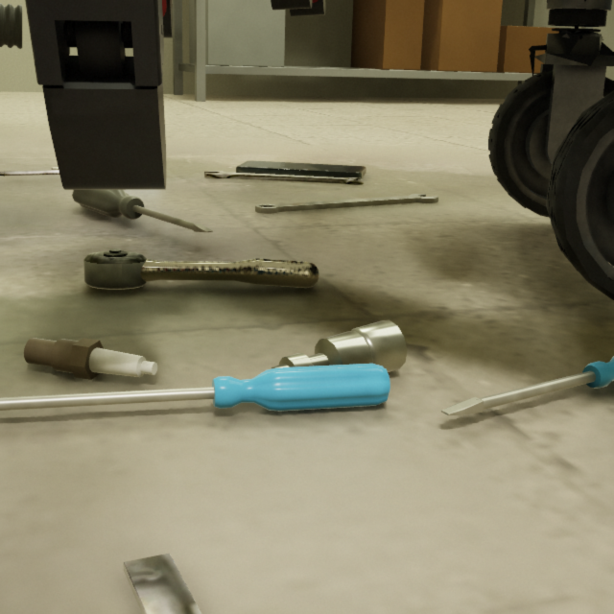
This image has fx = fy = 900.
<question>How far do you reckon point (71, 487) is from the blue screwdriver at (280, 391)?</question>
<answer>4.0in</answer>
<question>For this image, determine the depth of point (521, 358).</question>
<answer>19.2in</answer>
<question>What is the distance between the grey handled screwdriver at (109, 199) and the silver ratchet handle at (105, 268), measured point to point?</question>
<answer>10.2in</answer>
